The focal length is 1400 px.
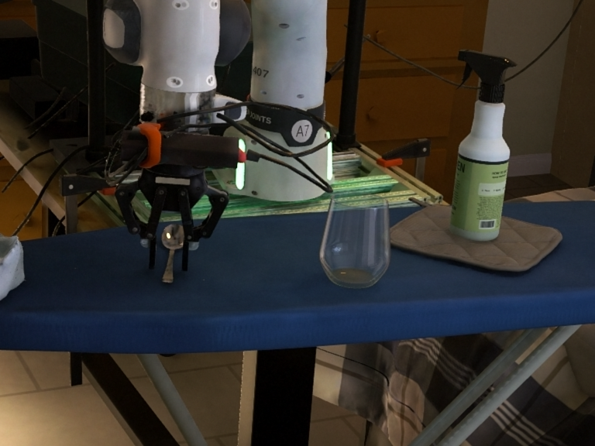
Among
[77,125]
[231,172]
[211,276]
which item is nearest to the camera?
[211,276]

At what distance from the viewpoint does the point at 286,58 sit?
2.037 m

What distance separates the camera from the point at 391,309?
1.655 m

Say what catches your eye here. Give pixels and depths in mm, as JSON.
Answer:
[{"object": "spoon", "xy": [174, 241], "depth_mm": 1798}, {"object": "quilted pot holder", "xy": [519, 243], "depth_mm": 1881}, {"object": "clear stemless glass", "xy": [353, 215], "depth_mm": 1662}, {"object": "spray bottle", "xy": [484, 204], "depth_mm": 1860}]

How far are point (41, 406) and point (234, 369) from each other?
1.608ft

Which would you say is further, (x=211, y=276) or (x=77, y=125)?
(x=77, y=125)

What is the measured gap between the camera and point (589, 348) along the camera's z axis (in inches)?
84.34

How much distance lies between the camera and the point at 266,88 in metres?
2.070

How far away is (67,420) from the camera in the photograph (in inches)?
122.30

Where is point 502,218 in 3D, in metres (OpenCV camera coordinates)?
(0.290, -0.006, 1.976)

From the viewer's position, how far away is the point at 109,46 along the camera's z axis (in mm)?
1657

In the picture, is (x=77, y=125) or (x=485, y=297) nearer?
(x=485, y=297)

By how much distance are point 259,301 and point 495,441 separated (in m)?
0.709

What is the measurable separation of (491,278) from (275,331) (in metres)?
0.323

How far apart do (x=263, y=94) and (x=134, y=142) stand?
551 millimetres

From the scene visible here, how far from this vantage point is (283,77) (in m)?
2.052

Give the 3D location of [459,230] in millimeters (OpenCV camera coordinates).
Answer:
(219, 10, 1881)

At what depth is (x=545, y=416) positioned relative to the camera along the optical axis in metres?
2.165
